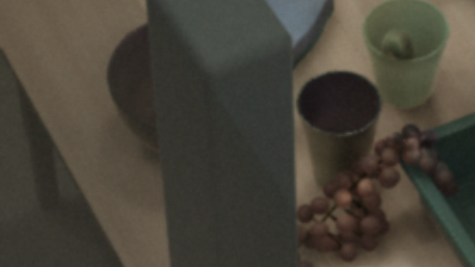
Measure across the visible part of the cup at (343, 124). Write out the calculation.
Real size ~ 8.6 cm
Edge pixels: (331, 71), (353, 164)
Size in the image = sqrt((353 - 331)**2 + (164 - 71)**2) = 96 px
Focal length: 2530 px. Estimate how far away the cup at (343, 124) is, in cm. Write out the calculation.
Depth = focal length * real size / size in the image = 2530 * 8.6 / 96 = 226.6 cm
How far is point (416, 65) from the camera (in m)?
2.302
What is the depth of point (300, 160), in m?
2.325
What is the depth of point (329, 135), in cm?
221.0
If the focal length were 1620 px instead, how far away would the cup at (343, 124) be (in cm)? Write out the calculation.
Depth = focal length * real size / size in the image = 1620 * 8.6 / 96 = 145.1 cm
